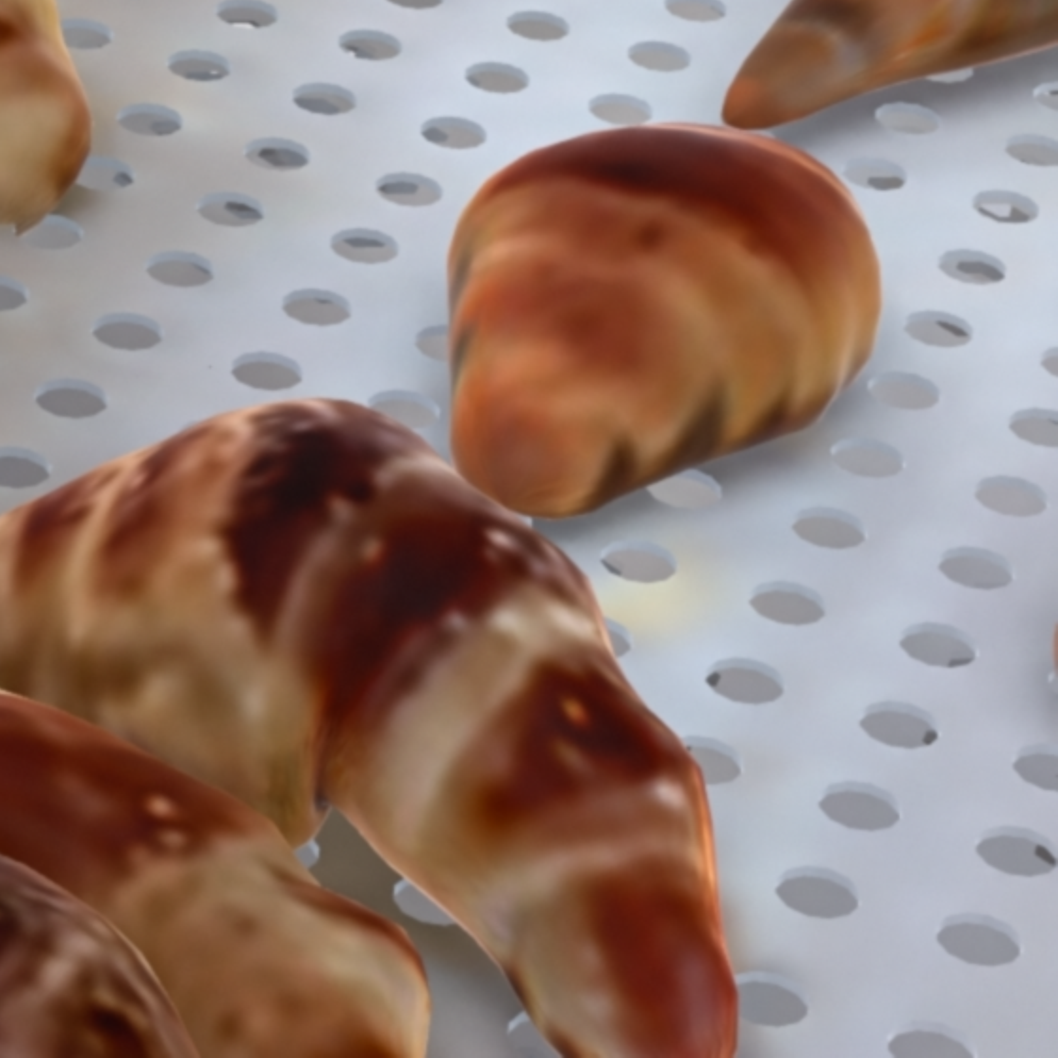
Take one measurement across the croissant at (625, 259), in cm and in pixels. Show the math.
True span: about 4.1 cm
Edge pixels: (577, 137), (705, 461)
Apparent span = sqrt((705 - 577)^2 + (461 - 137)^2) = 348 px
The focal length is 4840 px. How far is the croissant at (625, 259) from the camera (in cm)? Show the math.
Depth = focal length * true span / apparent span = 4840 * 4.1 / 348 = 57.0 cm
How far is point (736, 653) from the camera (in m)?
0.512
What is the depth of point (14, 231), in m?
0.576
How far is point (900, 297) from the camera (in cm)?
58.0
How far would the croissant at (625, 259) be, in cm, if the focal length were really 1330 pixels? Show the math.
Depth = focal length * true span / apparent span = 1330 * 4.1 / 348 = 15.7 cm
